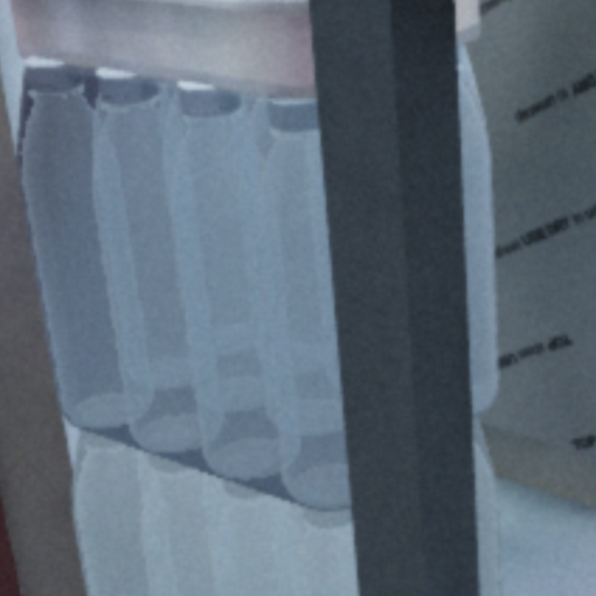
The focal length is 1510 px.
How far does the camera sit from point 462,26? Give it in centimetres. Roughly is fine.
81
depth of point 423,448
Give it in centimetres. Roughly is fine.
67
Guess how far point 431,80 is from the lens. Give it in centimetres. Roughly is fine.
62
Tell me the distance between point 538,94 and point 462,26. Give it in centimetres. Roughly is fine.
27
